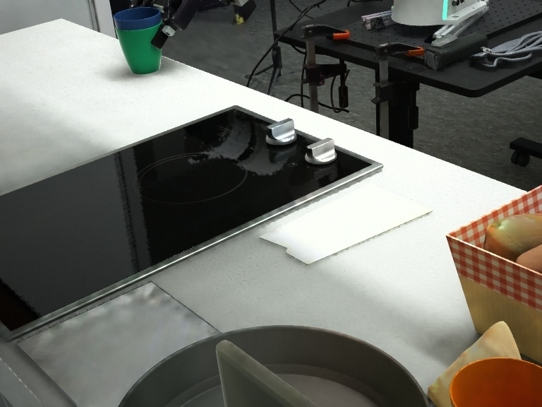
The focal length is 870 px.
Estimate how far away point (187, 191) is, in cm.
105.3
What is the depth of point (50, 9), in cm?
187.1
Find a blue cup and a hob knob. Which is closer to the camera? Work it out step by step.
Blue cup: pixel (140, 17), depth ~ 147.6 cm
Hob knob: pixel (322, 150), depth ~ 109.1 cm
Compare the depths: 109.1 < 147.6
Closer to the camera: hob knob
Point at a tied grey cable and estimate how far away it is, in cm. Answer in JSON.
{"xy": [506, 48], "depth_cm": 181.1}
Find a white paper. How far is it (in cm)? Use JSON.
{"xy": [375, 213], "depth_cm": 97.8}
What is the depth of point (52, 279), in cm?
90.2
